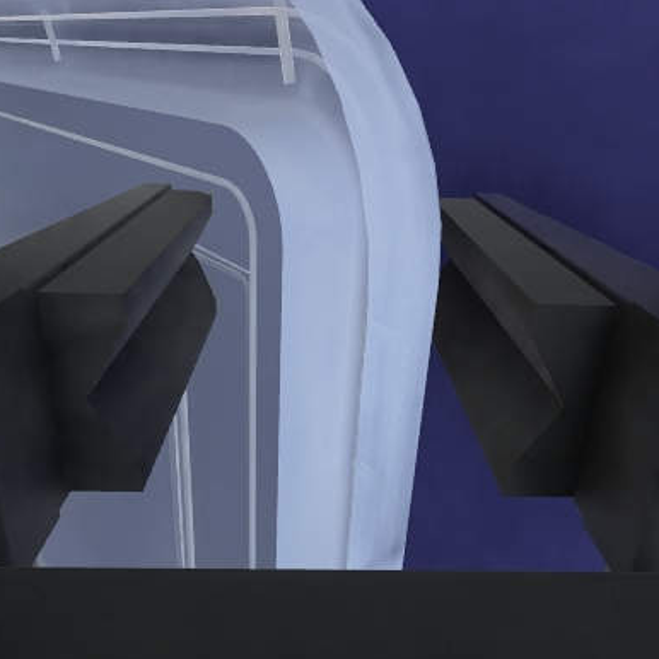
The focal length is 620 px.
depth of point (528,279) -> 0.063 m
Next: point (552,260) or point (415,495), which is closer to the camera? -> point (552,260)
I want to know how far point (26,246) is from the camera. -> 0.066 m
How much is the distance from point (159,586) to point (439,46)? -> 0.122 m
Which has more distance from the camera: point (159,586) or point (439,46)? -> point (439,46)
